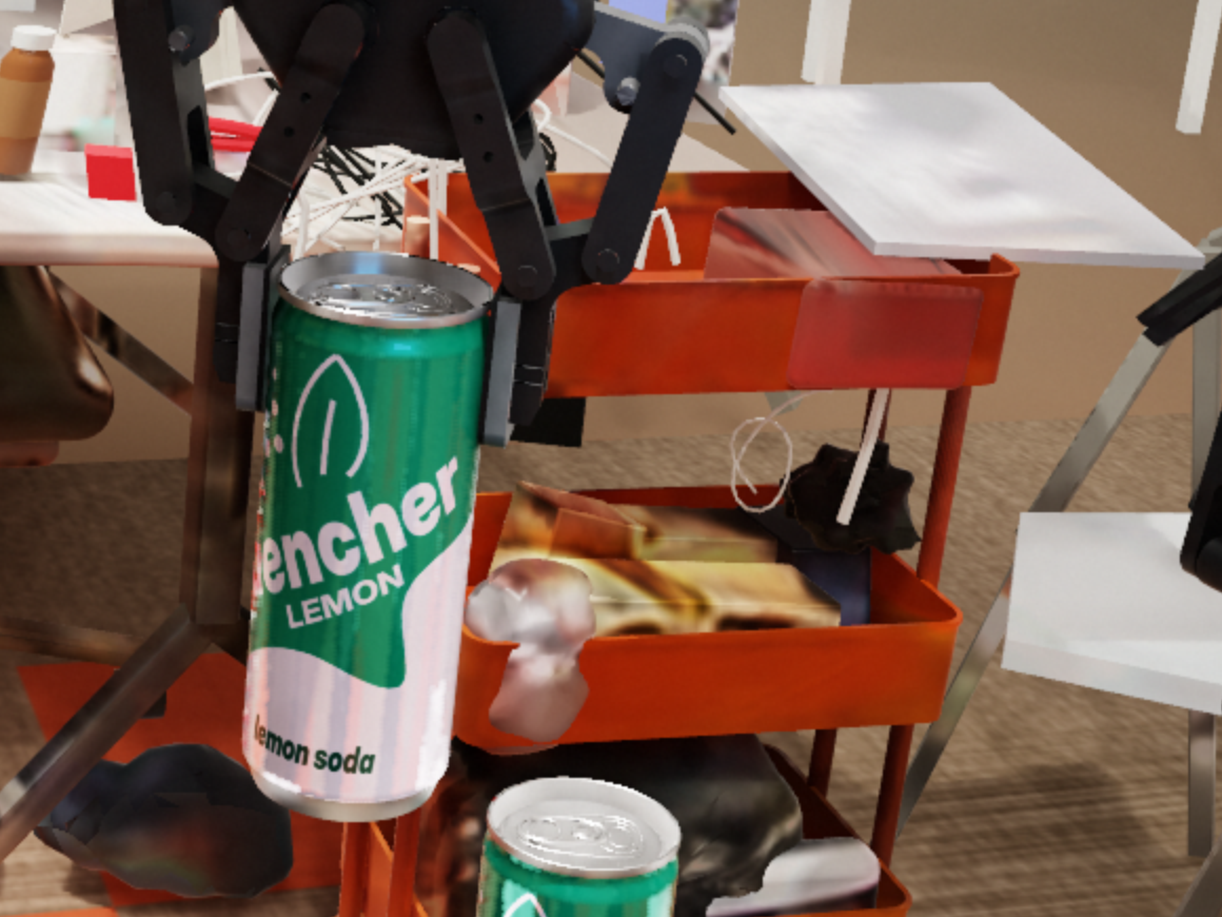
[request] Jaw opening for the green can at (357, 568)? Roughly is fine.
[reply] around 5 centimeters
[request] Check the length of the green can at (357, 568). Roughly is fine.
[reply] around 14 centimeters
